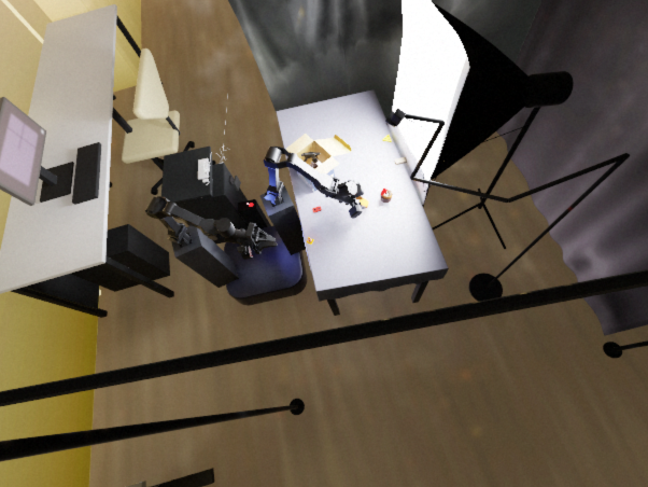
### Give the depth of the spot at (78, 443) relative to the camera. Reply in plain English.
0.49 meters, roughly.

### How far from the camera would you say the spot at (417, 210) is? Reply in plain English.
About 1.57 meters.

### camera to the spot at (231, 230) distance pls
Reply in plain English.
Roughly 1.24 meters from the viewpoint.

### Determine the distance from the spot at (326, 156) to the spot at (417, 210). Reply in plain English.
It comes to 0.51 meters.

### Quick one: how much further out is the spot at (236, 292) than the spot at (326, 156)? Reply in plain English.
The spot at (236, 292) sits 0.44 meters further back.

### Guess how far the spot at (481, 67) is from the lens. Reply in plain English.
About 1.31 meters from the camera.

